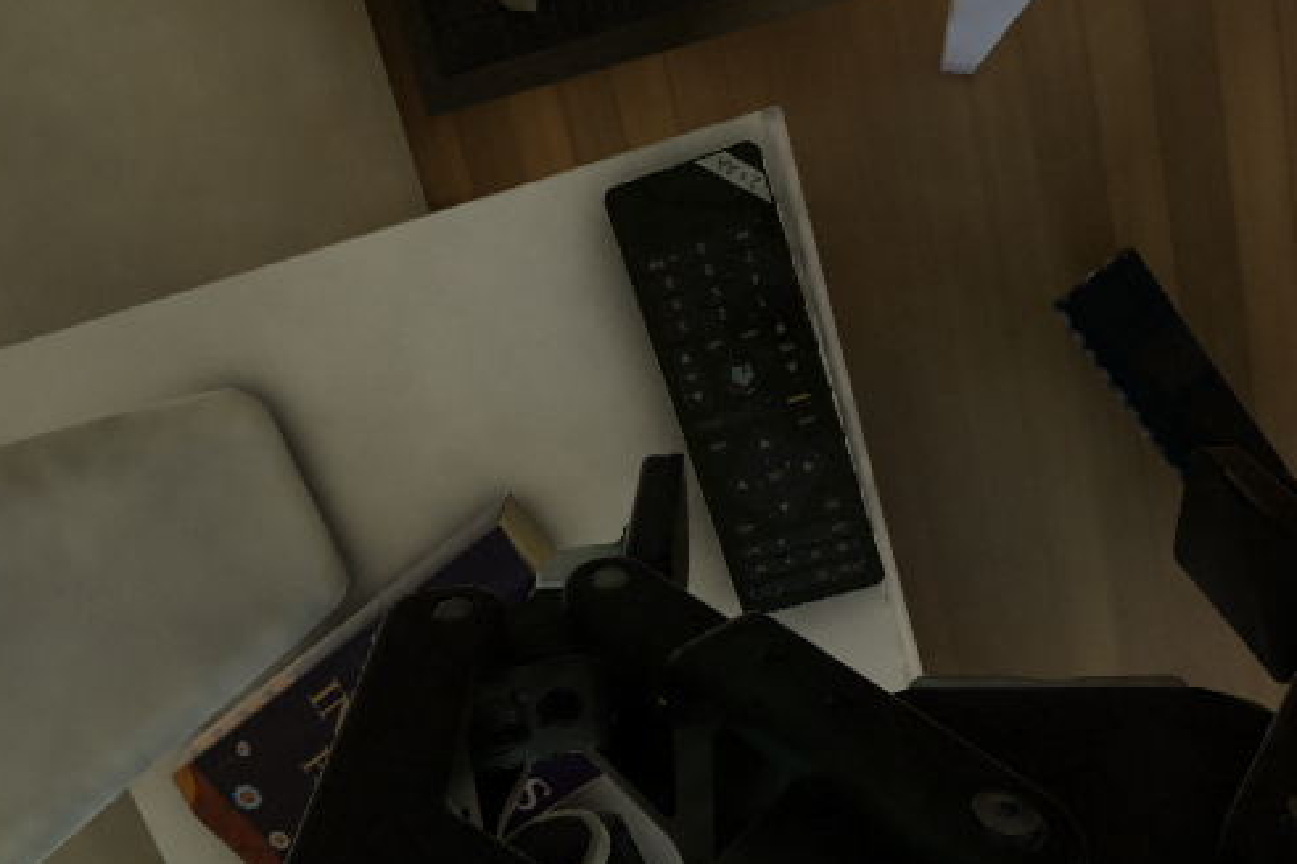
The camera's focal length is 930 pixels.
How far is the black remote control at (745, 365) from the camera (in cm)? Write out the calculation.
Physical size ~ 15.8 cm
Opposite edges: (678, 163), (823, 599)
Size in pixels = sqrt((823 - 678)**2 + (599 - 163)**2) = 459 px
Depth = focal length * physical size / size in pixels = 930 * 15.8 / 459 = 32.0 cm
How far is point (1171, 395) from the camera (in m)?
0.81
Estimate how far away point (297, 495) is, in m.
0.36
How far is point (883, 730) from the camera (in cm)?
8.4
